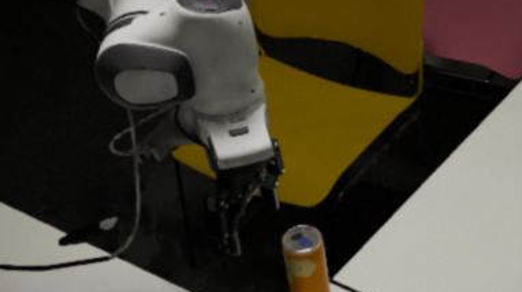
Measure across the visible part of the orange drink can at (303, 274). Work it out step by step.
Real size: about 5.6 cm
Endpoints: (288, 277), (327, 270)
Size in pixels = sqrt((327 - 288)^2 + (277 - 270)^2) = 40 px
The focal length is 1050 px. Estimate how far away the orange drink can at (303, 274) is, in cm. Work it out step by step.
Distance from the camera = focal length * real size / size in pixels = 1050 * 5.6 / 40 = 147.0 cm
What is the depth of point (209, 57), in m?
1.130
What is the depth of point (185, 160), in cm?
239.1
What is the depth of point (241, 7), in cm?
113.2
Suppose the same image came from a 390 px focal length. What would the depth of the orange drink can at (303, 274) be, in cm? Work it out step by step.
Distance from the camera = focal length * real size / size in pixels = 390 * 5.6 / 40 = 54.6 cm
